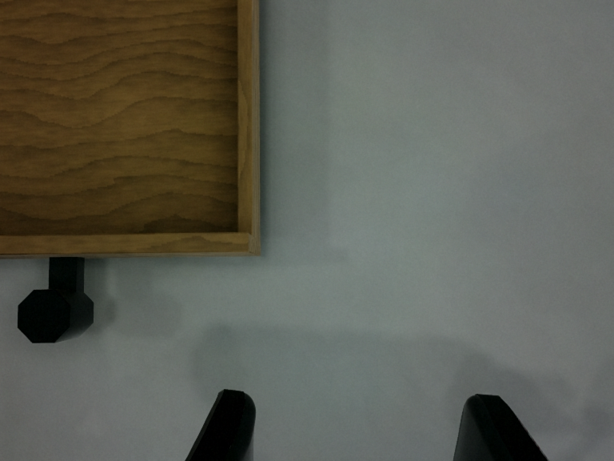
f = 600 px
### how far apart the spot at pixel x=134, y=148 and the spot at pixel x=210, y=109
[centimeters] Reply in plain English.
Estimated: 2.6 centimeters.

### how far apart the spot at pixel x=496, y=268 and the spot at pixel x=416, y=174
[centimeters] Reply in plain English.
Estimated: 3.9 centimeters.

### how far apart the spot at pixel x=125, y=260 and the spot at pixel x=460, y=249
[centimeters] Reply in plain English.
Estimated: 10.7 centimeters.

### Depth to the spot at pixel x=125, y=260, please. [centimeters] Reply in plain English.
19.4 centimeters from the camera.

